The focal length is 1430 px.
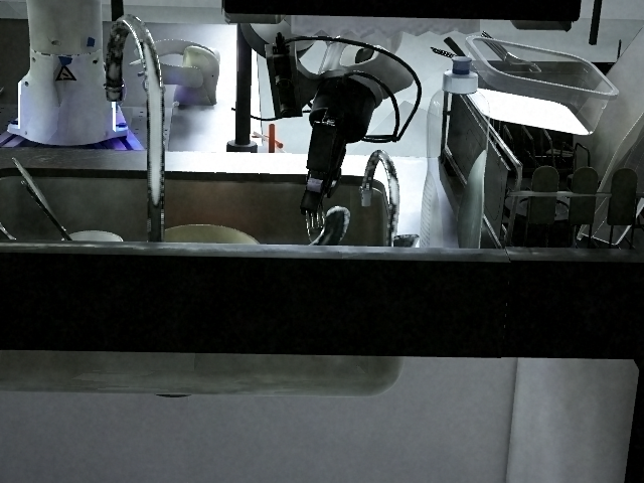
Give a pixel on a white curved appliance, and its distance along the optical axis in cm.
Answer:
[201,62], 256.8 cm

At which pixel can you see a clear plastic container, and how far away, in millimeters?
(546,97), 1685 millimeters

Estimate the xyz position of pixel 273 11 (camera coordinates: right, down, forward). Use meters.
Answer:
(-0.044, -0.208, 1.289)

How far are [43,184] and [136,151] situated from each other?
5.69 inches

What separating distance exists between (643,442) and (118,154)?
0.854 metres

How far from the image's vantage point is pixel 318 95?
5.786ft

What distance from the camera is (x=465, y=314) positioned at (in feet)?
4.587

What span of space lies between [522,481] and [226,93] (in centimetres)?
103.0

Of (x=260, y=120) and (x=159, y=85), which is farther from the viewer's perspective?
(x=260, y=120)

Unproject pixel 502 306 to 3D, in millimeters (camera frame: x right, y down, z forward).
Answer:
(177, 64, 1397)

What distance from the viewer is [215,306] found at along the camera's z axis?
1.385m

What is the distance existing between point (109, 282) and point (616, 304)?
0.495m

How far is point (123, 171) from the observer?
1.905m

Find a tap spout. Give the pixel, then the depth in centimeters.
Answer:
[155, 194], 143.0 centimeters

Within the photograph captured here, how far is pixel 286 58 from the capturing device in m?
1.732

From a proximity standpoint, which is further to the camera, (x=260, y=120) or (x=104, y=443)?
(x=260, y=120)

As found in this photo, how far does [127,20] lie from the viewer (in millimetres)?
1430

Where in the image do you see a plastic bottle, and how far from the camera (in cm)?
(443, 192), 141.8 cm

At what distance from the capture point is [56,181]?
1.907m

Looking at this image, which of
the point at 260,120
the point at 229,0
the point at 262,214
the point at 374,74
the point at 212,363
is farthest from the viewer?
the point at 260,120

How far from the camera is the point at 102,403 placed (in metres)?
2.095
